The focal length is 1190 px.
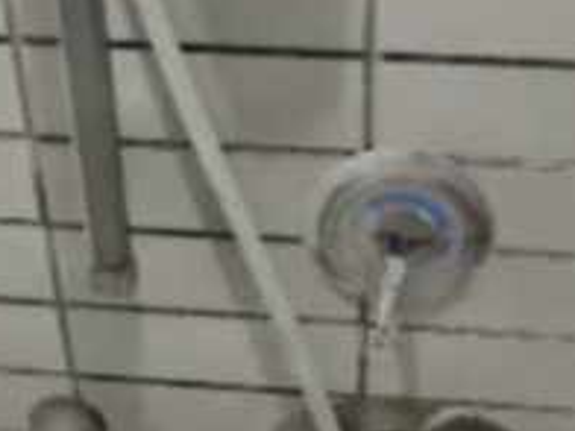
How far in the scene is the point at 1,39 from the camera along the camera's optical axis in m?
0.770

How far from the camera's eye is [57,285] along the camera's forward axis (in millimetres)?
893

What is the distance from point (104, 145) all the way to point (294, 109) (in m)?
0.127

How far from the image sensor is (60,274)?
87.0cm

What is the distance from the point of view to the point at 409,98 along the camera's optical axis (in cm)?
74.6

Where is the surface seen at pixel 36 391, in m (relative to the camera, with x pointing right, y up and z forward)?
(-0.200, -0.140, 0.947)

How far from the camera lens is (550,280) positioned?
0.818 m

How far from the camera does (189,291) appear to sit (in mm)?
865

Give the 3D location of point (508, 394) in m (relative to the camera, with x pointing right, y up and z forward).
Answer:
(0.165, -0.134, 0.887)

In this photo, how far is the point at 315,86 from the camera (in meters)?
0.749

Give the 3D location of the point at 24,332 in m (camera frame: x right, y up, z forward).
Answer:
(-0.201, -0.090, 0.910)

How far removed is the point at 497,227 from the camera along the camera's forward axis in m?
0.797

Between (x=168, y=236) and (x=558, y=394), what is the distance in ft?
1.022

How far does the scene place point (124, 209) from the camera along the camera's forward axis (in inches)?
32.02
